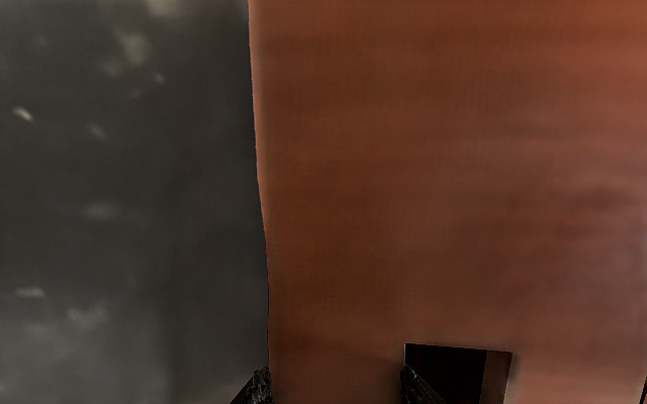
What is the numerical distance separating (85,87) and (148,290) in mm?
86

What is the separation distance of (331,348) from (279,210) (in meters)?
0.044

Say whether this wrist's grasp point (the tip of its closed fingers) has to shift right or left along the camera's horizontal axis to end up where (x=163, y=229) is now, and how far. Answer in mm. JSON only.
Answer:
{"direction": "left", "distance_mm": 72}

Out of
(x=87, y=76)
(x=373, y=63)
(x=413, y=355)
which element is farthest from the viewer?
(x=413, y=355)

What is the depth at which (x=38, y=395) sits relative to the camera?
0.391 feet

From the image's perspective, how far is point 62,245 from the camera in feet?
0.337

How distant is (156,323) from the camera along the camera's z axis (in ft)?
0.361

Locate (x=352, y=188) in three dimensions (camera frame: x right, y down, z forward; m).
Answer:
(0.007, -0.003, 0.060)

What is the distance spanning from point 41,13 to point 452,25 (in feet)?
0.445

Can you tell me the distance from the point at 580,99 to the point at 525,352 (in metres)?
0.069

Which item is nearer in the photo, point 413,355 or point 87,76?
point 87,76

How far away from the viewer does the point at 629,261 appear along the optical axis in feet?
0.206

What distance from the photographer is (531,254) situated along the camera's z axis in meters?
0.063

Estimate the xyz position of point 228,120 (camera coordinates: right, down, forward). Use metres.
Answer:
(-0.036, -0.031, 0.090)

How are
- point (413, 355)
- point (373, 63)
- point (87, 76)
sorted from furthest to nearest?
point (413, 355) → point (87, 76) → point (373, 63)

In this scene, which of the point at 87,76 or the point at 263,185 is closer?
the point at 263,185

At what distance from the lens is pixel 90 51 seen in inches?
3.39

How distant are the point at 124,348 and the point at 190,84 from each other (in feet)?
0.413

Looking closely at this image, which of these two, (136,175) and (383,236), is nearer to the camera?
(383,236)

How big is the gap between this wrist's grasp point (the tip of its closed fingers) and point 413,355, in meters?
0.053

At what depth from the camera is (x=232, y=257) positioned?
0.335ft

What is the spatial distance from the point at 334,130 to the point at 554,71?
52 millimetres

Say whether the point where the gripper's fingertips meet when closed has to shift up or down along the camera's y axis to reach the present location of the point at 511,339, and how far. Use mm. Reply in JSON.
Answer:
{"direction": "up", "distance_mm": 19}

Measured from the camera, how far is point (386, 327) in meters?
0.067

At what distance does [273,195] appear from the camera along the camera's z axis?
6.1 centimetres

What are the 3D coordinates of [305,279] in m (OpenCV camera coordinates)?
(-0.005, 0.021, 0.065)

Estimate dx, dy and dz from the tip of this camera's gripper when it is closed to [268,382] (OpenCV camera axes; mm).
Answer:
(-20, -6, -7)
